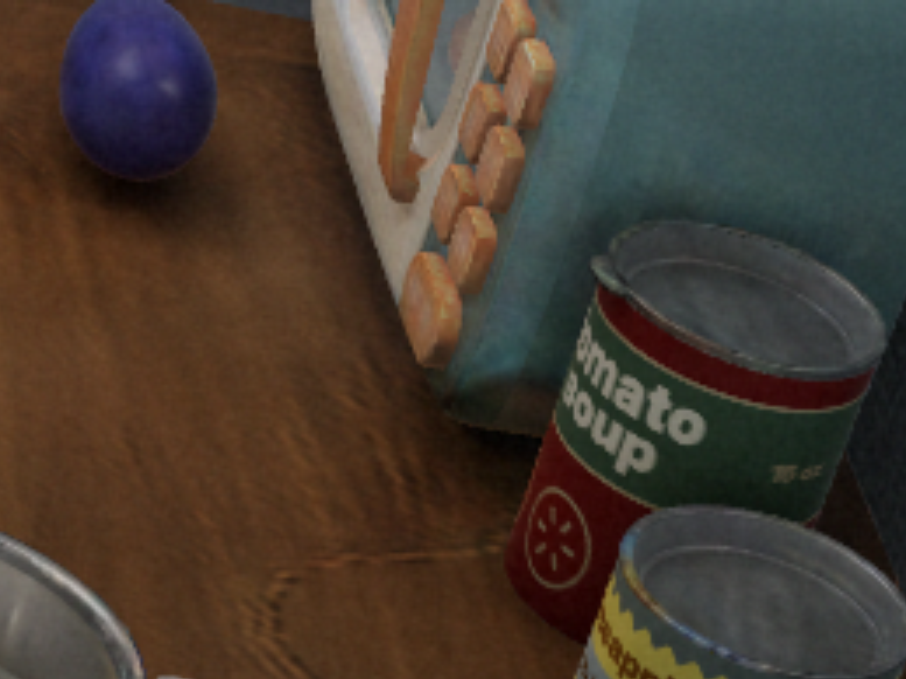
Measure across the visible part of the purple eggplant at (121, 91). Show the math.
Actual size ~ 3.9 cm
Edge pixels: (59, 91), (216, 91)
Size in pixels = 216 - 59 = 157 px
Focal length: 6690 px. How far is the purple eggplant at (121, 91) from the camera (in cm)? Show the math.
Depth = focal length * actual size / size in pixels = 6690 * 3.9 / 157 = 166.2 cm
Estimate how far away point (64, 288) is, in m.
1.602
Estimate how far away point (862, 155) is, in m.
1.546
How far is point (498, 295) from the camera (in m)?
1.551
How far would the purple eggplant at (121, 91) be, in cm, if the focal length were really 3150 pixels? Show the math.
Depth = focal length * actual size / size in pixels = 3150 * 3.9 / 157 = 78.2 cm
